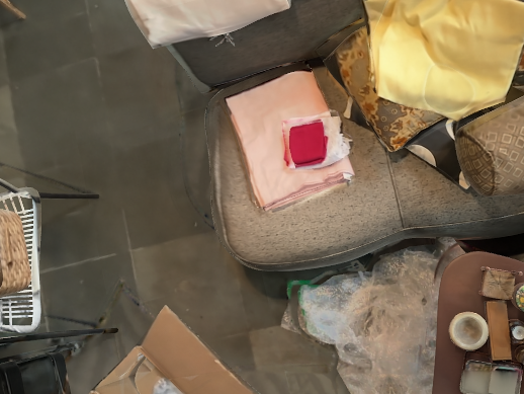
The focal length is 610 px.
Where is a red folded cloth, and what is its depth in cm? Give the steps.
Position in the image: (313, 138)
Edge pixels: (304, 124), (310, 163)
Span in pixels = √((310 − 304)² + (163 − 124)²) = 39 px
Actual span ≈ 12.8 cm
Depth = focal length × actual span / span in pixels = 610 × 12.8 / 39 = 200.2 cm
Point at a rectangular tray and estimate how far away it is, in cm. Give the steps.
Position in the image: (504, 382)
Edge pixels: (462, 370), (520, 384)
Span in pixels = √((520 − 462)² + (384 − 370)²) = 60 px
Actual span ≈ 17.4 cm
Depth = focal length × actual span / span in pixels = 610 × 17.4 / 60 = 176.9 cm
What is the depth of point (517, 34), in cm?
165.4
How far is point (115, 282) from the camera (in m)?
2.58
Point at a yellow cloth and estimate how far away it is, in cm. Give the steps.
Position in the image: (463, 38)
Edge pixels: (374, 60), (520, 60)
Span in pixels = 520 − 374 = 146 px
Actual span ≈ 40.6 cm
Depth = focal length × actual span / span in pixels = 610 × 40.6 / 146 = 169.6 cm
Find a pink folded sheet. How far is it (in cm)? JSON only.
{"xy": [286, 106], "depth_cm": 199.7}
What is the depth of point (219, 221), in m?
2.08
